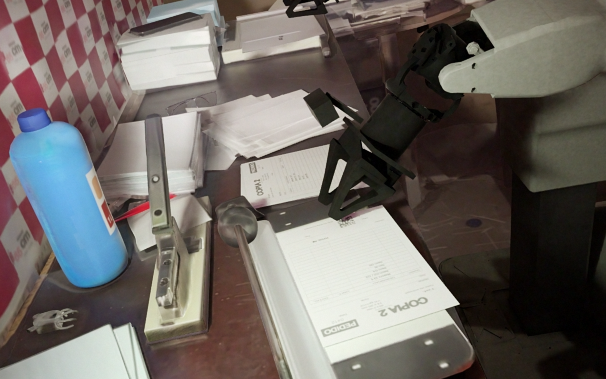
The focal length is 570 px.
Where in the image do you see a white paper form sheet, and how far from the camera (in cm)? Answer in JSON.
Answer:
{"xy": [363, 263], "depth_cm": 62.0}

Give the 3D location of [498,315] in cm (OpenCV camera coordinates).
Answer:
(44.8, 28.8, 131.3)

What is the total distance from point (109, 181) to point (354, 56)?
3.776 ft

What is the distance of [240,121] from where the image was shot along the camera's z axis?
3.455ft

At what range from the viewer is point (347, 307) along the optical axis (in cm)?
56.6

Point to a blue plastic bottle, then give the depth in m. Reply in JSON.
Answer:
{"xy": [39, 169], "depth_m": 0.612}

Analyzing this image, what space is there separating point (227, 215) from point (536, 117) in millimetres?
576

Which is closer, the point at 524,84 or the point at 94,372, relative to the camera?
the point at 94,372

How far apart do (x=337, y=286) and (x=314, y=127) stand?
448 mm

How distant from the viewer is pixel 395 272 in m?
0.60

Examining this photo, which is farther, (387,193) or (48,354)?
(387,193)

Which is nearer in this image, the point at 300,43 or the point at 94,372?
the point at 94,372

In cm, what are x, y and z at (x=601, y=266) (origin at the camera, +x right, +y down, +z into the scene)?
(62.8, 16.1, 120.4)

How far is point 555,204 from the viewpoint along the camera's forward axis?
3.551 feet

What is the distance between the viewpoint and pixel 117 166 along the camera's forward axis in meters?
0.88

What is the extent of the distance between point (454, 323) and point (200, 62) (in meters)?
0.95

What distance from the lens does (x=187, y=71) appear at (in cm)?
131.0

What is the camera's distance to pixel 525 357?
3.930 feet

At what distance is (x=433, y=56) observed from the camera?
0.61 m
